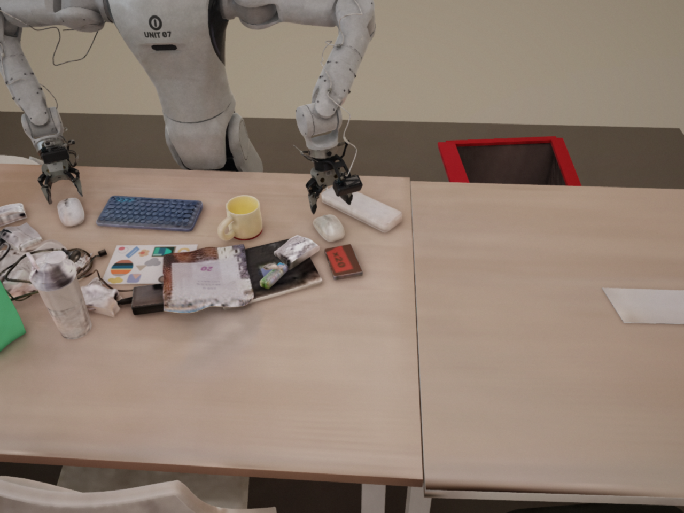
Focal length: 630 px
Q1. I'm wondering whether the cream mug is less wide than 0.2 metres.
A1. yes

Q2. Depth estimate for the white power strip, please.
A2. About 1.77 metres from the camera.

